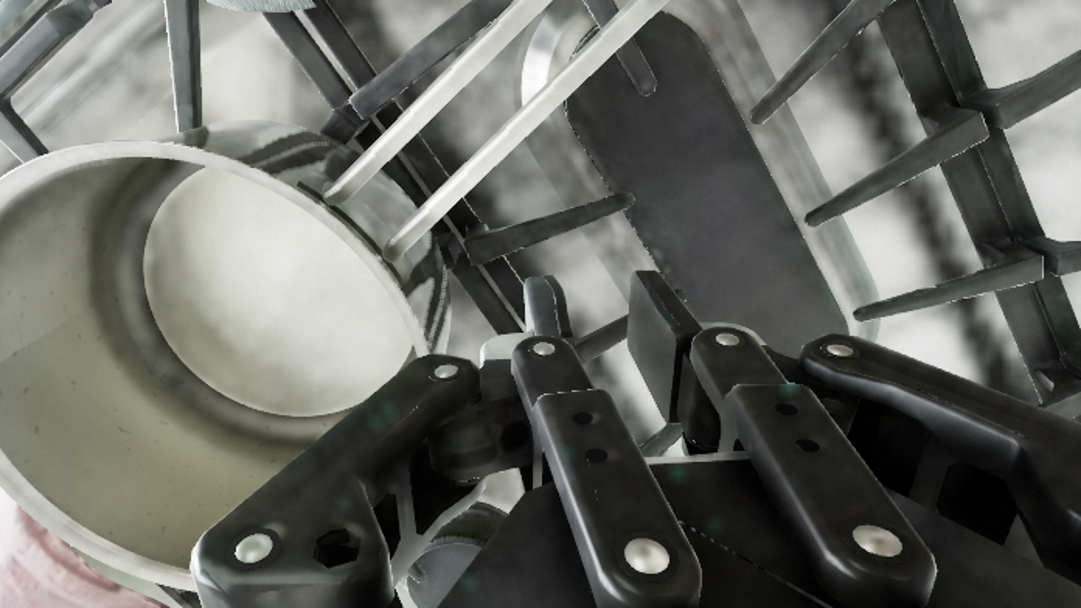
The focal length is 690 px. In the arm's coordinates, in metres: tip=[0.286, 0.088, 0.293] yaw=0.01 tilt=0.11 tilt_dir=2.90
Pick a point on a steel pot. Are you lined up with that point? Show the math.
Steel pot: pixel (101, 272)
Going straight down, the gripper lands at: (558, 159)
Gap right in the image ≈ -0.207 m
Gap up in the image ≈ -0.031 m
Image right, in the arm's axes = (cos(yaw), sin(yaw)) = (cos(0.01), sin(0.01)) = (1.000, 0.010)
Image up, in the arm's axes = (-sin(yaw), cos(yaw)) = (-0.010, 1.000)
Move = gap right × image right + gap up × image up = -0.207 × (1.000, 0.010) + (-0.031) × (-0.010, 1.000) = (-0.207, -0.033) m
Goal = tip + move = (0.286, 0.088) + (-0.207, -0.033) = (0.079, 0.055) m
Distance to move = √((-0.207)² + (-0.033)²) = 0.210 m
Lined up (within 0.02 m)? 0.210 ≥ 0.02, so no
